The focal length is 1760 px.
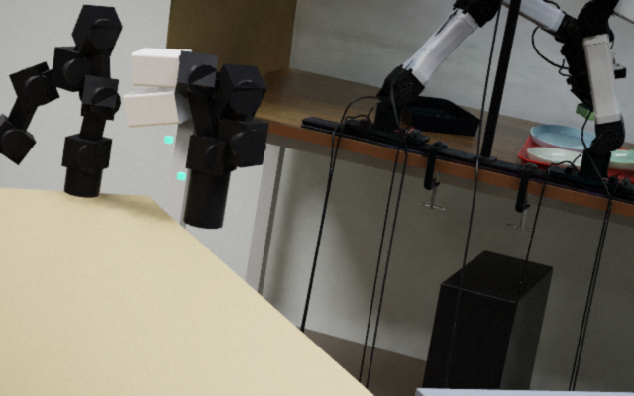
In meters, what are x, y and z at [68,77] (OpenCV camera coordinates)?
(-0.448, -0.217, 3.170)

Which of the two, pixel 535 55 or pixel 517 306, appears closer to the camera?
pixel 517 306

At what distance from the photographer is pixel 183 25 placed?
428.9 centimetres

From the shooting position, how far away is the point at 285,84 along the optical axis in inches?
185.48

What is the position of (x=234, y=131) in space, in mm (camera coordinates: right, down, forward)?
(-145, -118, 3088)

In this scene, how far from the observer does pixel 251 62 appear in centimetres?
473.0

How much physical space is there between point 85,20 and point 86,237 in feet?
1.413

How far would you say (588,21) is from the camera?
12.621 feet

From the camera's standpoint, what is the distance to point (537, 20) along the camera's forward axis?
416.9cm

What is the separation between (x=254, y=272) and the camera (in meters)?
5.039

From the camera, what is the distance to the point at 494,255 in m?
4.574

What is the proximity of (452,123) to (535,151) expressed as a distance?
0.239 meters

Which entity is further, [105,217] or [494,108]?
[494,108]

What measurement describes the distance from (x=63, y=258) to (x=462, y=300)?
1.601 metres

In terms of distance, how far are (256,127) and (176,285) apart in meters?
0.432

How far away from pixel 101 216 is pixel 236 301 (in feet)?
1.538

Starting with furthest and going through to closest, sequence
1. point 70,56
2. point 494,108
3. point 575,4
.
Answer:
point 575,4 → point 494,108 → point 70,56

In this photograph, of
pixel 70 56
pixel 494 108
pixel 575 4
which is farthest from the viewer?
pixel 575 4

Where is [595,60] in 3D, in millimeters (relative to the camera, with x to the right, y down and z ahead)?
(615, -303, 3878)

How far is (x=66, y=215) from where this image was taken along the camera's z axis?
3079 mm

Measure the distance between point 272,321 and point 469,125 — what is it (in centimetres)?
180.7

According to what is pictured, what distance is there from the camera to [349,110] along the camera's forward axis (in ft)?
14.714
